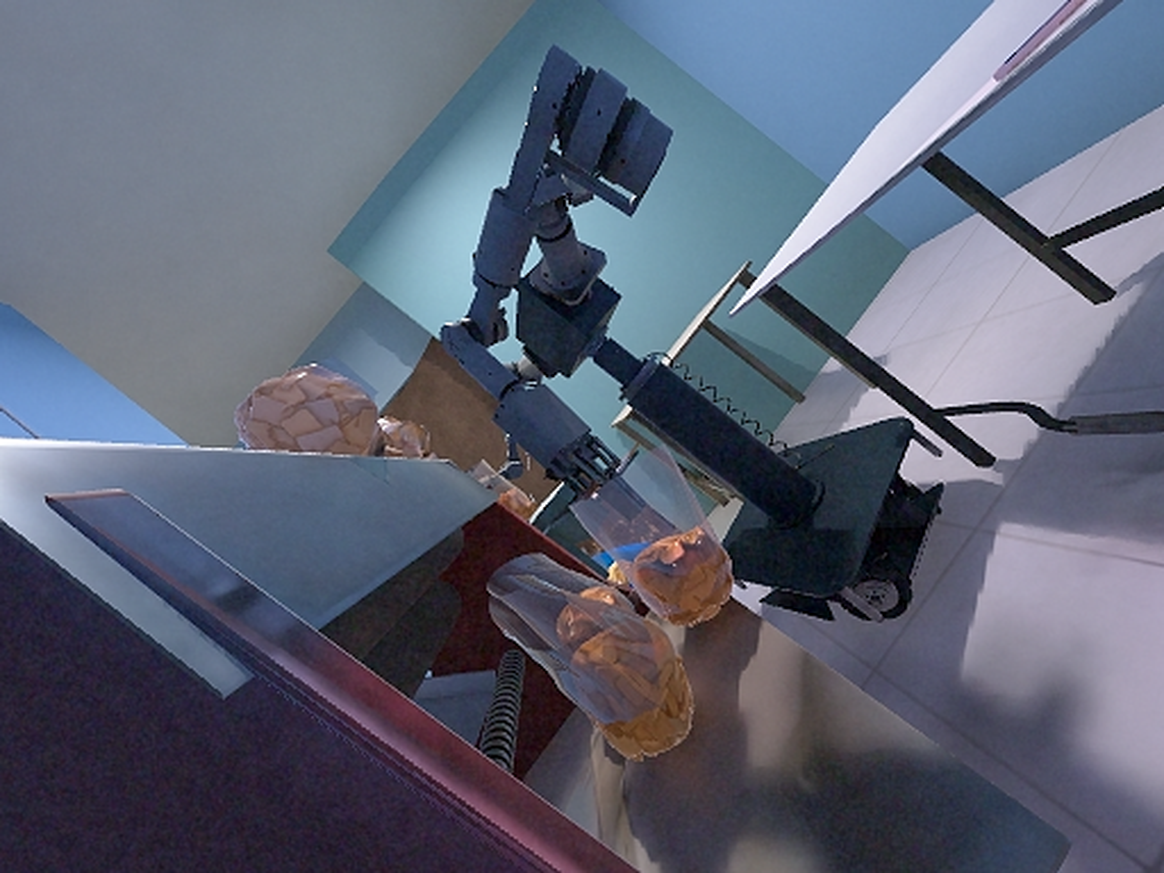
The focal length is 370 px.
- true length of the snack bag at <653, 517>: 19.1 centimeters
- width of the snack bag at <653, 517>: 12.2 centimeters
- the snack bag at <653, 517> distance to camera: 41.9 centimeters
